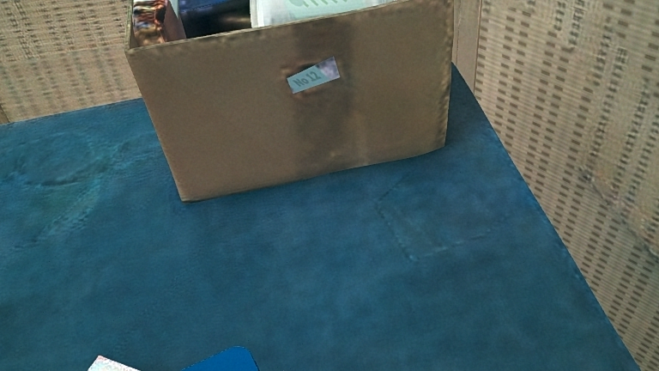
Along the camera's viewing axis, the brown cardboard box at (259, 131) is 49.6 cm out.
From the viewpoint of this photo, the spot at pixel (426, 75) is 48.9 cm away.
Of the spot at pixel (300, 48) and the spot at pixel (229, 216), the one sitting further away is the spot at pixel (229, 216).
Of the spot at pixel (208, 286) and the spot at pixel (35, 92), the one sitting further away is the spot at pixel (35, 92).
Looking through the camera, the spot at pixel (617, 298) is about 100.6 cm away.
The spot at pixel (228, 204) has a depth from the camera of 53.2 cm.
